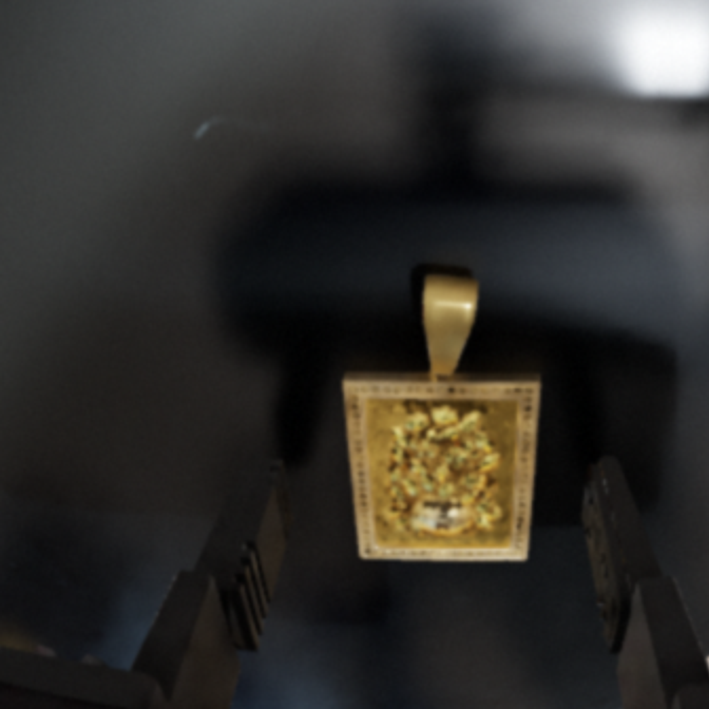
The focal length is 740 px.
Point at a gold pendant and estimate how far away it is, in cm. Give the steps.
Position in the image: (471, 469)
Edge pixels: (346, 417), (538, 417)
Size in pixels = 538 - 346 = 192 px
Physical size ≈ 3.8 cm
Distance from the camera = focal length * physical size / size in pixels = 740 * 3.8 / 192 = 14.6 cm
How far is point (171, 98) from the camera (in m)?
0.12
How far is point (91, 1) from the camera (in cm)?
11.2
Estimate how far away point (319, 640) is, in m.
0.18
